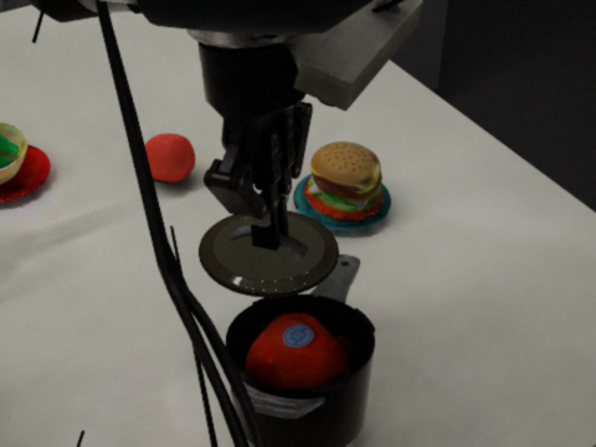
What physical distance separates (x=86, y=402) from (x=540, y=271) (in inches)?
17.35

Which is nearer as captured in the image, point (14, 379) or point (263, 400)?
point (263, 400)

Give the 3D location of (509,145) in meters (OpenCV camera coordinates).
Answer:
(0.519, -0.190, 2.424)

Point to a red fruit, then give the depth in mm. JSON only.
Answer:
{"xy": [167, 167], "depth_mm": 990}

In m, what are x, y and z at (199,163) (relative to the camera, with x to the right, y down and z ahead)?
(-0.106, -0.065, 1.054)

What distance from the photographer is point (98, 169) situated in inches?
40.94

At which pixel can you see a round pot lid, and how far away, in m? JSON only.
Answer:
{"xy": [306, 247], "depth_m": 0.772}

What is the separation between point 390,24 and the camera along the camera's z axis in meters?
0.659

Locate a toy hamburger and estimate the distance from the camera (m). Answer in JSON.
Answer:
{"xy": [340, 160], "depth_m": 0.953}

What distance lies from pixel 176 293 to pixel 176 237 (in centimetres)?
57.3

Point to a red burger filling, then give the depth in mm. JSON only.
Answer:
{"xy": [370, 211], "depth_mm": 971}

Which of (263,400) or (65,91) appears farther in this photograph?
(65,91)

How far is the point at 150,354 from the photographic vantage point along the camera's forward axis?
843mm

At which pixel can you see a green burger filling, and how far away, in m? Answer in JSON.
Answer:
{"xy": [323, 200], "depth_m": 0.971}

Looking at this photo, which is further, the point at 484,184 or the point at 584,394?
the point at 484,184

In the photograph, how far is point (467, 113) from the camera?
252.7 centimetres

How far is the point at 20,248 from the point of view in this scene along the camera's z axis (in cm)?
94.0

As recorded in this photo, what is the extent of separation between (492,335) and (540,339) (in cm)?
4.2

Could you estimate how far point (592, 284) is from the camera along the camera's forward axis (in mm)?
930

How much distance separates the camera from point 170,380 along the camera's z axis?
2.695ft

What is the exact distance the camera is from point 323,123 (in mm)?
1120

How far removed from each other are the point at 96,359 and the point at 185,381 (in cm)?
8.2
